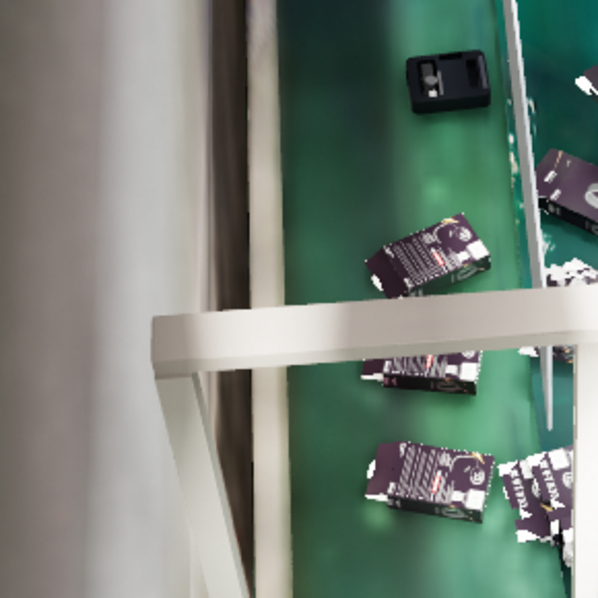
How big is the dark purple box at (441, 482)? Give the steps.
True size ≈ 19.5 cm
Opposite edges: (369, 470), (490, 490)
Apparent size = √((490 − 369)² + (490 − 470)²) = 123 px
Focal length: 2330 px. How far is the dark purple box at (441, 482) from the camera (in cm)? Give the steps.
Depth = focal length × true size / apparent size = 2330 × 19.5 / 123 = 369.4 cm
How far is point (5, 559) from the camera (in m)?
1.960
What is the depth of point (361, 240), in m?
3.926
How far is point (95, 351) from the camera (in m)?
2.568
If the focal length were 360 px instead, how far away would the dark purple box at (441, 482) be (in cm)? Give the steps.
Depth = focal length × true size / apparent size = 360 × 19.5 / 123 = 57.1 cm
